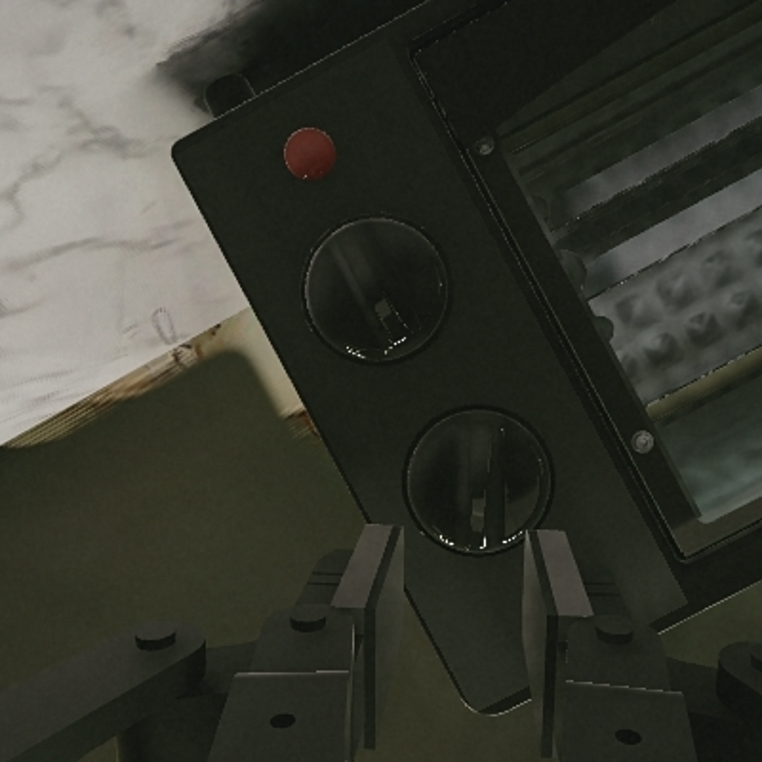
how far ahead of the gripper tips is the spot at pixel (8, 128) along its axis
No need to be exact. Approx. 0.08 m.
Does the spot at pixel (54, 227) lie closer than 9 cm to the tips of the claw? no
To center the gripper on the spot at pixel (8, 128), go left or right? It's left for the spot at pixel (8, 128).
